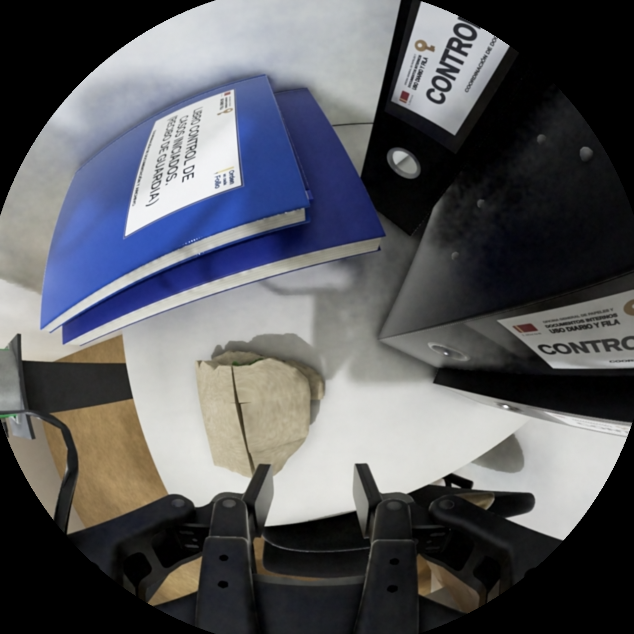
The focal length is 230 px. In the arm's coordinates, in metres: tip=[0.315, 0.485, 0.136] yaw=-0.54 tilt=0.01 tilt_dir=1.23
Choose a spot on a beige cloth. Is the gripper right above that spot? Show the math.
Beige cloth: pixel (267, 418)
Going straight down, the gripper lands at: (315, 424)
Error right in the image ~ -0.035 m
Error up in the image ~ 0.018 m
Image right, in the arm's axes = (cos(yaw), sin(yaw)) = (cos(-0.54), sin(-0.54)) = (0.858, -0.514)
Image up, in the arm's axes = (-sin(yaw), cos(yaw)) = (0.514, 0.858)
Move = error right * image right + error up * image up = -0.035 * (0.858, -0.514) + 0.018 * (0.514, 0.858) = (-0.021, 0.033) m
Goal = tip + move = (0.315, 0.485) + (-0.021, 0.033) = (0.294, 0.518) m
Distance to move = sqrt((-0.021)**2 + 0.033**2) = 0.039 m
Lined up (within 0.02 m)? 0.039 >= 0.02, so no
